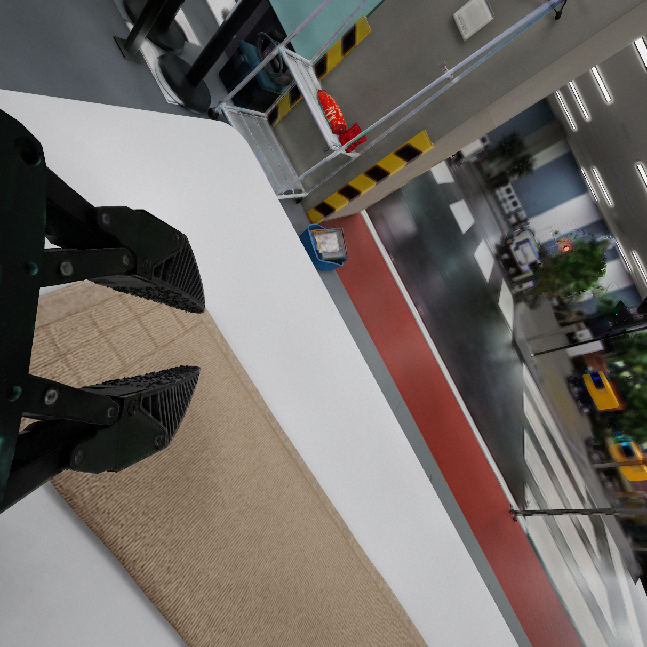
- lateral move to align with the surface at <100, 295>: Left: 9.7 cm.
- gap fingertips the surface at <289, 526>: 21.6 cm.
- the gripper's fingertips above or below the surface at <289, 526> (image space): Above.
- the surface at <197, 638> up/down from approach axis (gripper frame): Down: 19.3 cm.
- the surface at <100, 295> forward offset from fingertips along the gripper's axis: 4.8 cm.
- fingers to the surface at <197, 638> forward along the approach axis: 5.2 cm.
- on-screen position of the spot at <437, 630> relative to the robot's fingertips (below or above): Below.
